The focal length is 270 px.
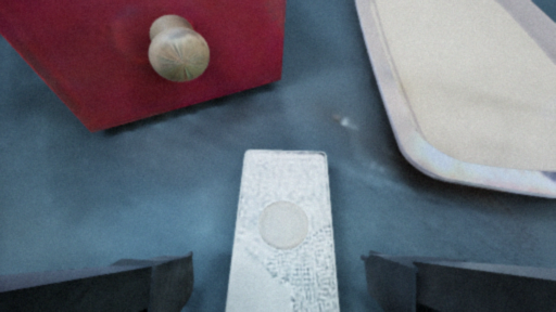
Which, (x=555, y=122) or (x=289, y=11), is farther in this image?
(x=289, y=11)

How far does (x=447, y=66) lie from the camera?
19.0 cm

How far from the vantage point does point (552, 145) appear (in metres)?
0.152

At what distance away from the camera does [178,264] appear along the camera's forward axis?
0.087 metres

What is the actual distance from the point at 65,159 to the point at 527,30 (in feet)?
1.100

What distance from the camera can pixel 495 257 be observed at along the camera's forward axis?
0.119 meters

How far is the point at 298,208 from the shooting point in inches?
4.17

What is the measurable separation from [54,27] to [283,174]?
10.1 cm

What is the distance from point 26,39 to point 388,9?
0.798 feet

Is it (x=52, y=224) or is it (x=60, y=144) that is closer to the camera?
(x=52, y=224)

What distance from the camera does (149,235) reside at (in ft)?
0.396

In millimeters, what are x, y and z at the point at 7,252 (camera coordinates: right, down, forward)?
(-115, 41, 115)

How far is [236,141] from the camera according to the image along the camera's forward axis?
0.152 metres

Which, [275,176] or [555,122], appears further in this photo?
[555,122]

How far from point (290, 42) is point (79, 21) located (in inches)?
5.45

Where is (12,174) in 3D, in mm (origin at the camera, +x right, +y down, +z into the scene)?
(-133, 10, 136)

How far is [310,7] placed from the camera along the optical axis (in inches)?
9.31

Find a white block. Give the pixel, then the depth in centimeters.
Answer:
[269,273], 9.3 centimeters
